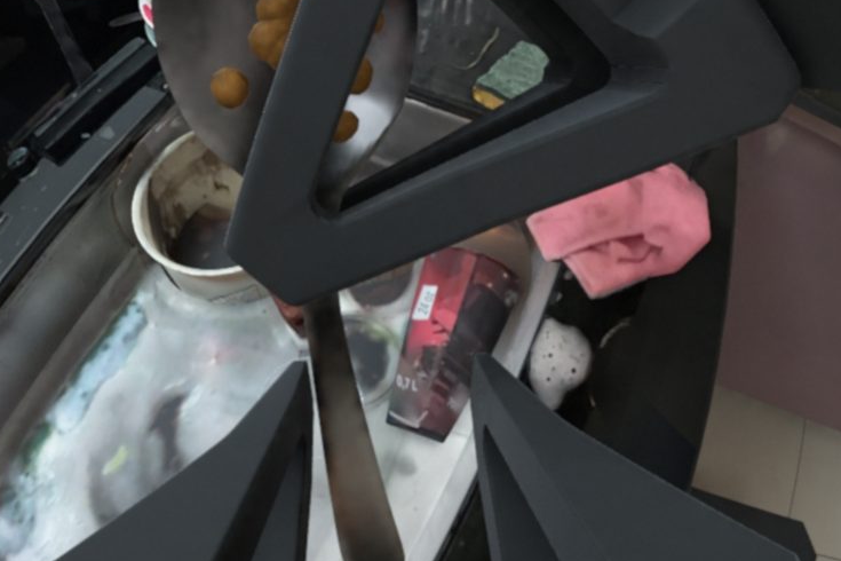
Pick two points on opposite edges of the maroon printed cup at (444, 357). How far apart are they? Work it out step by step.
True span ~ 14.8 cm
Edge pixels: (418, 436), (480, 251)
Span in pixels = sqrt((480 - 418)**2 + (436 - 251)**2) = 195 px
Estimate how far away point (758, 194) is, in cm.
63.4
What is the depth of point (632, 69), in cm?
6.6
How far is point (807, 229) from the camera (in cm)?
62.2
